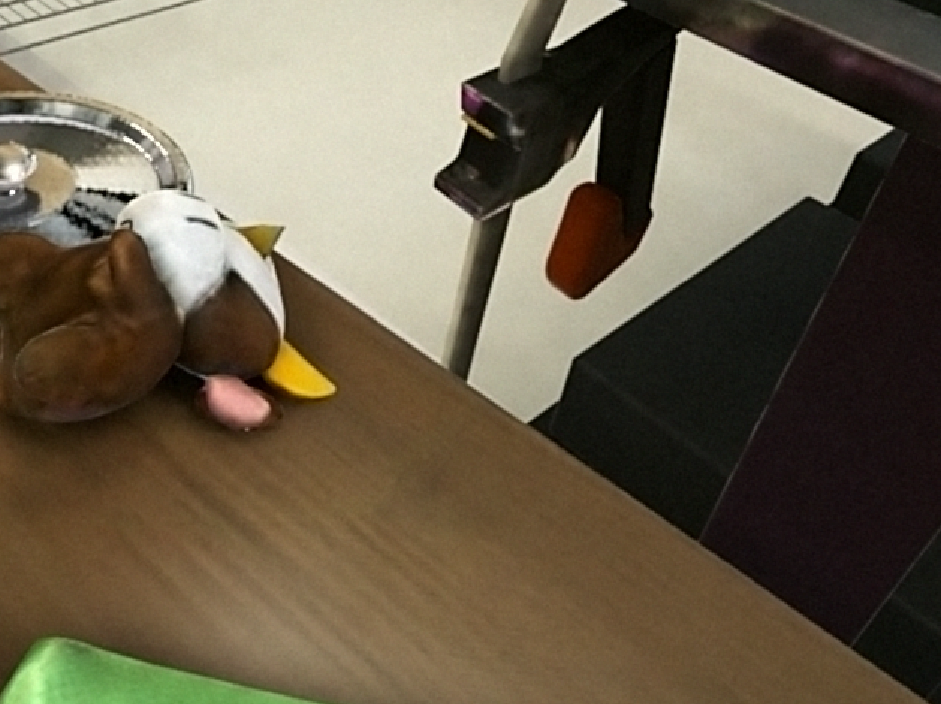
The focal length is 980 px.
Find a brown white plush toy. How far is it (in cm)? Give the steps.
Position in the image: (63, 299)
Opposite edges: (1, 339), (280, 299)
Size in the image = sqrt((280 - 1)^2 + (339 - 299)^2) = 282 px
Physical size: about 5.7 cm
Depth = focal length * physical size / size in the image = 980 * 5.7 / 282 = 19.8 cm
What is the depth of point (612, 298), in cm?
137.9
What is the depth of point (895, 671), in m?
0.738
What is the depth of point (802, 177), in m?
1.708
